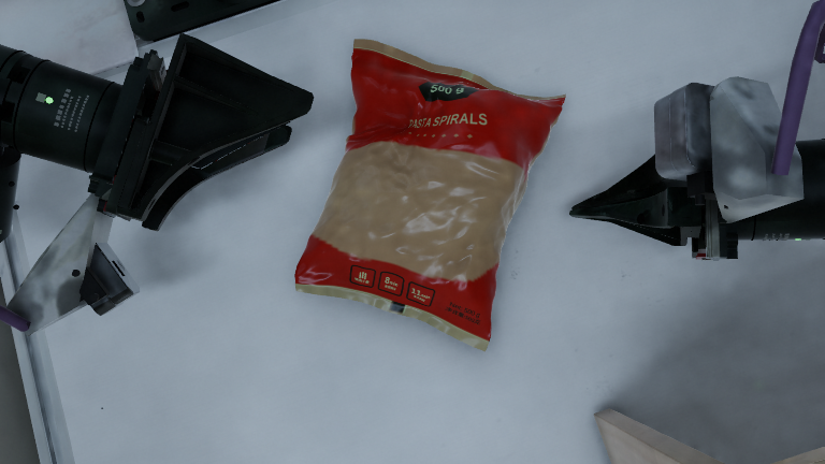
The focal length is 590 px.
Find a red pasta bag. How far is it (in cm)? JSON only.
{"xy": [380, 249], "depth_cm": 42.3}
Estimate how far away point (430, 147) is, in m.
0.424
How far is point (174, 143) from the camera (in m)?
0.326
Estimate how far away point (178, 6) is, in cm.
50.9
